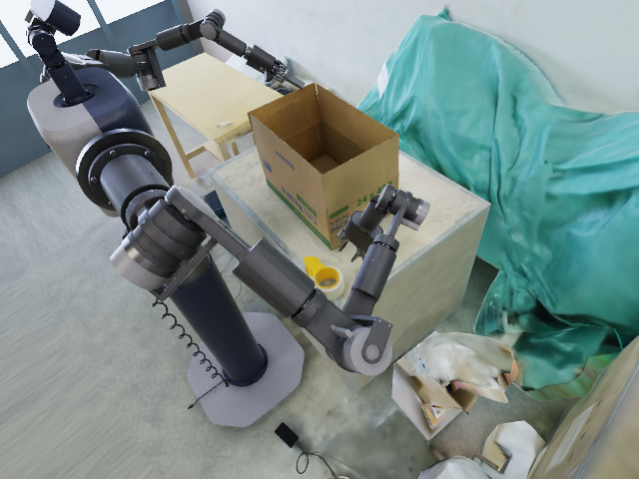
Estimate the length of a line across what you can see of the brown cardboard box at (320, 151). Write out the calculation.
Real span ≈ 43.0 cm
Edges: (277, 194), (363, 111)
Apparent span = √((363 - 277)² + (194 - 111)²) = 120 px
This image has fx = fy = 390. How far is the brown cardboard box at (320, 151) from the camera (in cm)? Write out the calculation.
Distance = focal length × real span / apparent span = 390 × 43.0 / 120 = 139.8 cm
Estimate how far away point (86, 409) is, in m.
1.792
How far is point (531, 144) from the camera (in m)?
1.387
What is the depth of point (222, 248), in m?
2.344
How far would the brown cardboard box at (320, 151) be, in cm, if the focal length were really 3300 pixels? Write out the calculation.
Distance = focal length × real span / apparent span = 3300 × 43.0 / 120 = 1182.5 cm
